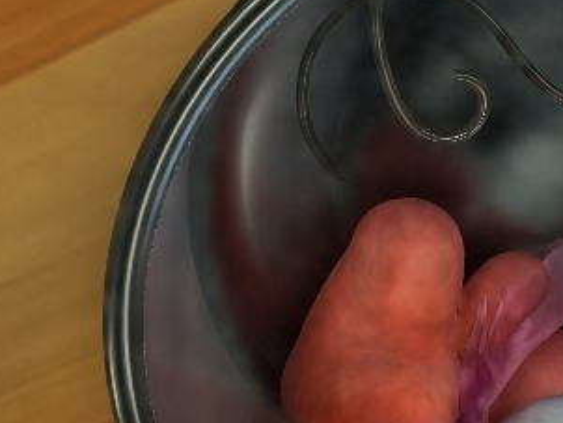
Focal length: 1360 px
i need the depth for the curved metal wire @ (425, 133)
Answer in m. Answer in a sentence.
The estimated depth of the curved metal wire @ (425, 133) from the camera is 0.207 m.

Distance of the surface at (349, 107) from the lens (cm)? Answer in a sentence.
Looking through the camera, the surface at (349, 107) is about 21.1 cm away.

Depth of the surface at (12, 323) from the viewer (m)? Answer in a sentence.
The surface at (12, 323) lies at roughly 0.232 m from the camera.

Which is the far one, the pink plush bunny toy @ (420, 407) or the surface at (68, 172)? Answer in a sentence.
Of the pink plush bunny toy @ (420, 407) and the surface at (68, 172), the one with the larger depth is the surface at (68, 172).

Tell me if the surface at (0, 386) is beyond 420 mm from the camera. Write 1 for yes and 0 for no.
0

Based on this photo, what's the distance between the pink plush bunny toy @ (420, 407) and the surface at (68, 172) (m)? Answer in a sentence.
The vector from the pink plush bunny toy @ (420, 407) to the surface at (68, 172) has a length of 0.071 m.

